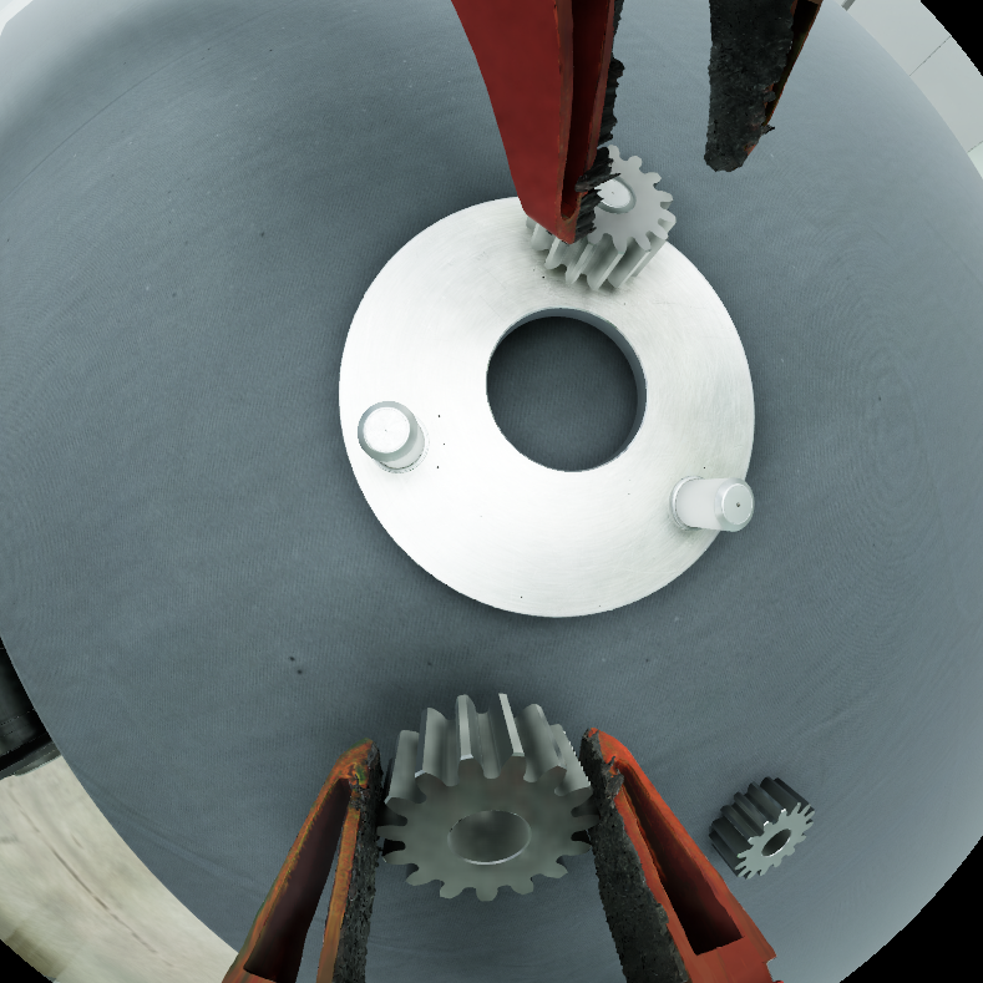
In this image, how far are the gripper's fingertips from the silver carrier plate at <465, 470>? 8.0 centimeters
